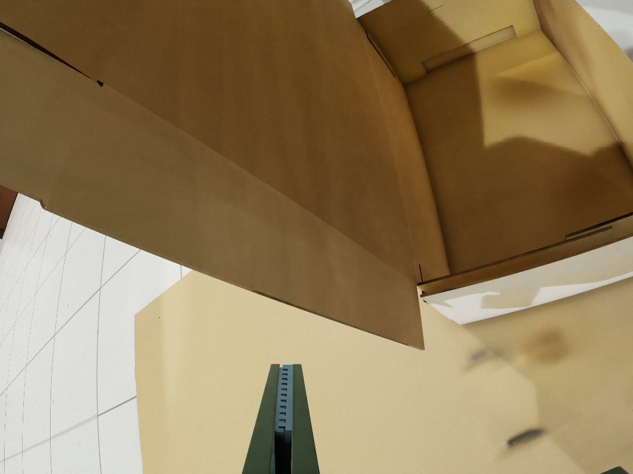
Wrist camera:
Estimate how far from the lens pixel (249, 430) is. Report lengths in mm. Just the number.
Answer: 342
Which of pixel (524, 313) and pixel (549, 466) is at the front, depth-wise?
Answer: pixel (549, 466)
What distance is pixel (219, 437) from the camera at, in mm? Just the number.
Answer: 358
